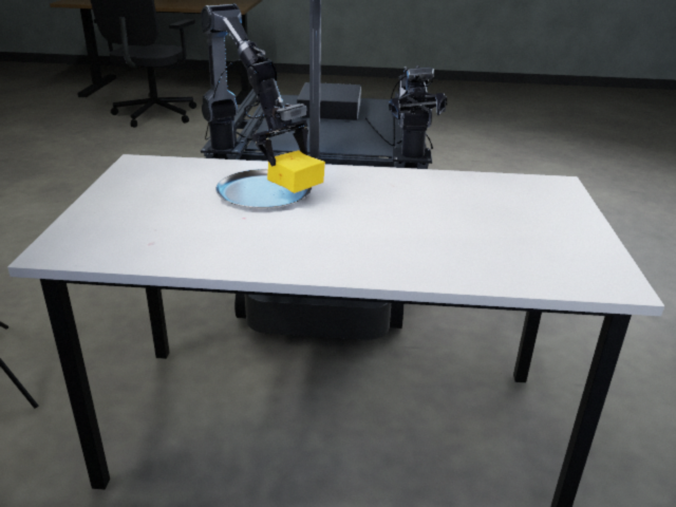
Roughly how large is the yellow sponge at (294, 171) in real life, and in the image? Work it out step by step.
True size ≈ 13.4 cm
Endpoints: (275, 163), (321, 183)
Apparent size = √((321 - 275)² + (183 - 163)²) = 50 px
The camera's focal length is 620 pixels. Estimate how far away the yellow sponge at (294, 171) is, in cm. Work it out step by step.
Distance = focal length × true size / apparent size = 620 × 13.4 / 50 = 166.2 cm
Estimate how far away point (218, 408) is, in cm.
205.6
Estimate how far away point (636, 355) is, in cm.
235.1
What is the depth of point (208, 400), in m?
2.085
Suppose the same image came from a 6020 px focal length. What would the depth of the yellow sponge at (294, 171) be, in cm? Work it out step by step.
Distance = focal length × true size / apparent size = 6020 × 13.4 / 50 = 1613.4 cm
